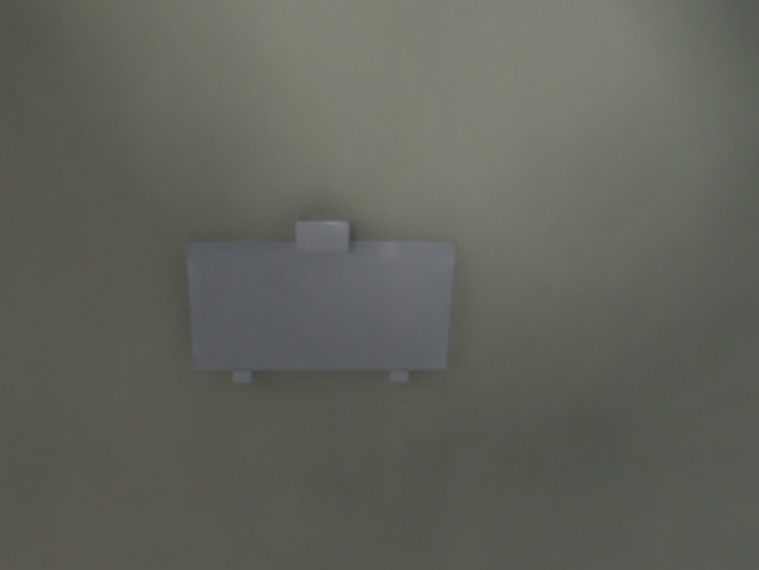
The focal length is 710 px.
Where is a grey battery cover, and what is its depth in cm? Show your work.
Location: (234, 285)
Edge pixels: (189, 298), (451, 298)
Size in pixels = 451 - 189 = 262 px
Physical size: about 5.8 cm
Depth = focal length * physical size / size in pixels = 710 * 5.8 / 262 = 15.7 cm
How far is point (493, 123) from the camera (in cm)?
14.6
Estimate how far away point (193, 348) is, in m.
0.161
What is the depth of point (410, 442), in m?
0.173
